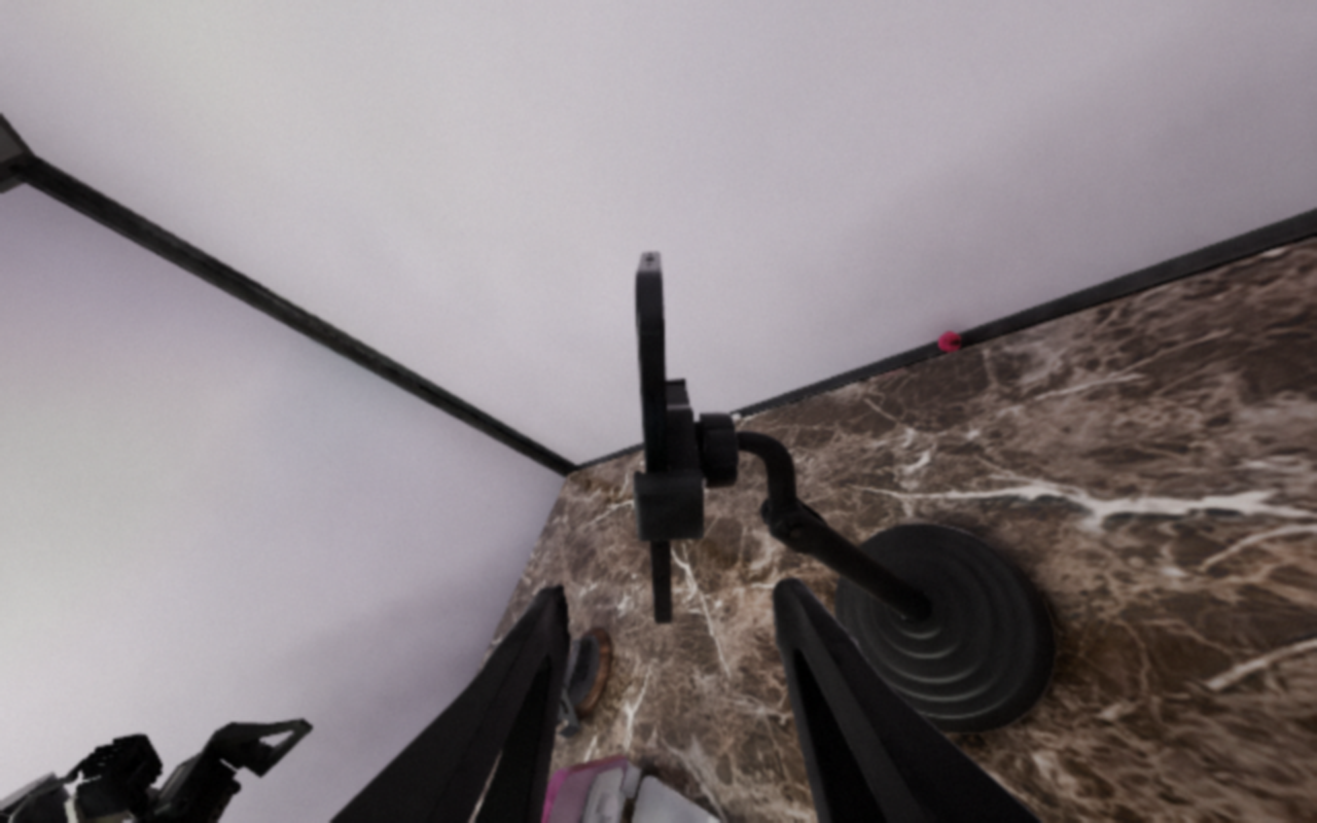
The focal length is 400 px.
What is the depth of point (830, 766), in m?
0.076
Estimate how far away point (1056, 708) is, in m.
0.188
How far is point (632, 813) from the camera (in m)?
0.325
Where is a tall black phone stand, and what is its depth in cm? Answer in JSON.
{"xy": [986, 624], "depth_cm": 20.8}
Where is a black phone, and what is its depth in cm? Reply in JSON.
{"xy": [653, 396], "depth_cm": 11.6}
